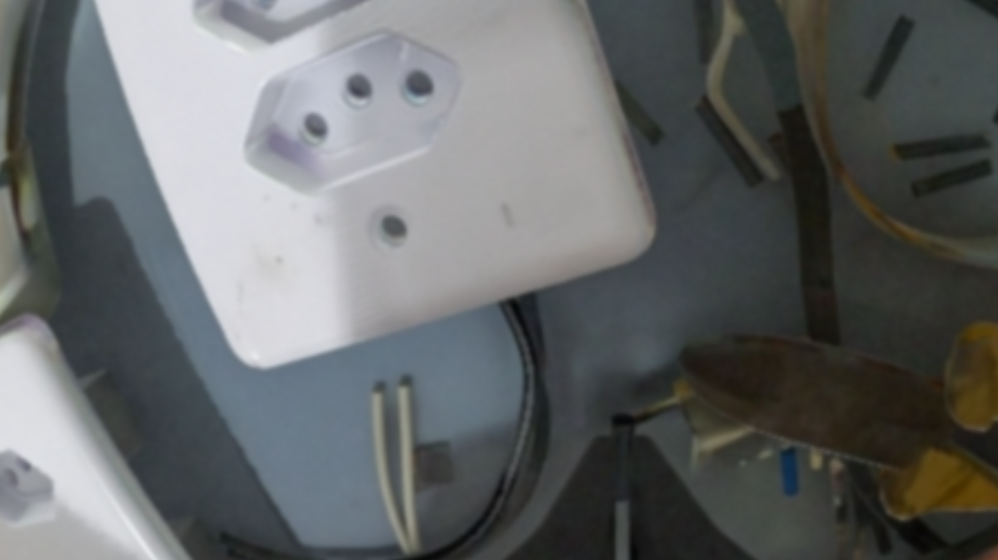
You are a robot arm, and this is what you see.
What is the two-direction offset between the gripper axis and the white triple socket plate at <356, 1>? left by 1.6 in, up by 2.6 in
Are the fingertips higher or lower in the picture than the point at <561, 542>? higher
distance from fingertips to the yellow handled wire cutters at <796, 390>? 1.7 in
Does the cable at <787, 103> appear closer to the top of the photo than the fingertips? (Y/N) Y
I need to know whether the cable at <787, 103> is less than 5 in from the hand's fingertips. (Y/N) Y
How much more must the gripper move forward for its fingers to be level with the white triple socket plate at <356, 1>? 0.9 in
